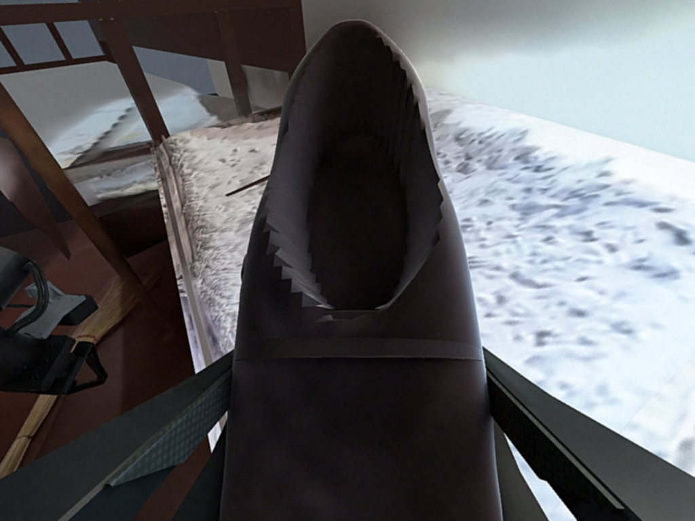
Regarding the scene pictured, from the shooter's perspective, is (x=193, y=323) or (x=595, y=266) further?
(x=595, y=266)

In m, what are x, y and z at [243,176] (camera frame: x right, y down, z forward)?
(-0.132, -0.106, 0.371)

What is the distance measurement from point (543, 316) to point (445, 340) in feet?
0.600

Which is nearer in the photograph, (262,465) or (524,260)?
(262,465)

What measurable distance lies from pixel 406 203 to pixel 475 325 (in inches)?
2.33

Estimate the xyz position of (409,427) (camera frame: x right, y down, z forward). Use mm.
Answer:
(13, 35, 61)

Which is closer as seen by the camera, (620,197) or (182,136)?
(620,197)

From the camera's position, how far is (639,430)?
0.154 meters

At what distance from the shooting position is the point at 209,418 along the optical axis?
0.063m

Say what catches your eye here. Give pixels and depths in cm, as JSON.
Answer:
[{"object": "dark clog", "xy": [398, 333], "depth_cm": 6.0}]

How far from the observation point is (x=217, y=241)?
0.888 feet

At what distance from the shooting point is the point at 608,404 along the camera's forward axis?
0.520ft

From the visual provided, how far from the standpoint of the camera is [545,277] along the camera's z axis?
23.2cm

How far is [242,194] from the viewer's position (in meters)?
0.338

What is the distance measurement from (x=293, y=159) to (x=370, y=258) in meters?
0.043

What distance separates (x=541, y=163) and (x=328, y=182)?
330mm

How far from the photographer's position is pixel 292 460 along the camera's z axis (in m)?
0.063

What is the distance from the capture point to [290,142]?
95 mm
